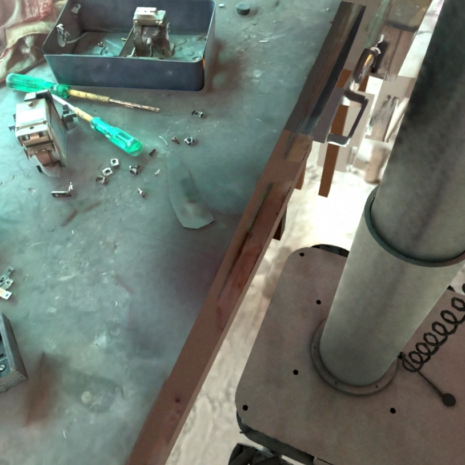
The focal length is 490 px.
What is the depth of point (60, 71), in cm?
67.5
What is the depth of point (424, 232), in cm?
60.0
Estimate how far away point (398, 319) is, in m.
0.780
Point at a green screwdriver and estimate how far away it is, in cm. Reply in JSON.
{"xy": [31, 86], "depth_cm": 68.0}
